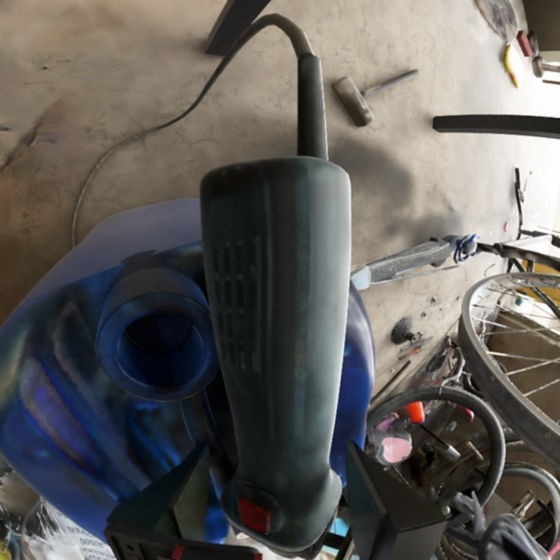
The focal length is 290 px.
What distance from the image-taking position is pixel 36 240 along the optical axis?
40.4 centimetres

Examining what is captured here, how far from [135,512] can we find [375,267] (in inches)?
24.17

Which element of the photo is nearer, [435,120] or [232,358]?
[232,358]

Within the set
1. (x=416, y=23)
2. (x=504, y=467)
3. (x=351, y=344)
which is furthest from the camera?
(x=504, y=467)

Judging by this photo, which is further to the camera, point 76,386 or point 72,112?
point 72,112

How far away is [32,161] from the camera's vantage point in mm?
356

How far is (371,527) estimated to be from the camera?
9.1 centimetres

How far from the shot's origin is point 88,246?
0.21 meters

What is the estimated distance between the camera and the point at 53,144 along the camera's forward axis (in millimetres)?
366

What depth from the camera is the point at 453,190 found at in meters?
0.82

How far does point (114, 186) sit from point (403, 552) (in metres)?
0.58

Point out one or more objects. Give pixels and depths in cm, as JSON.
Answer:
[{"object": "bicycle", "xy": [495, 391], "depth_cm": 23.2}, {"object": "hammer", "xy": [346, 90], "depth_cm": 52.5}, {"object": "black tyre", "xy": [386, 407], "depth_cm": 98.2}, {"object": "grey green angle grinder", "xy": [269, 236], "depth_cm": 8.5}, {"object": "black sprocket cassette", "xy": [403, 332], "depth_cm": 88.1}, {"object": "grinder cord", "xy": [290, 30], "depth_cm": 8.5}]

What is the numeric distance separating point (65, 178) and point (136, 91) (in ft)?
0.66

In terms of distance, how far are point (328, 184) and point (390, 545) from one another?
136 mm

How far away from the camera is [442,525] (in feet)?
0.24

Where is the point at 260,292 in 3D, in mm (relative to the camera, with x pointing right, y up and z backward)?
(-6, -4, -92)

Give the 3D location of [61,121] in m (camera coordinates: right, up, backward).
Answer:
(-0.387, 0.281, -0.358)

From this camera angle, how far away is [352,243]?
70.8 centimetres
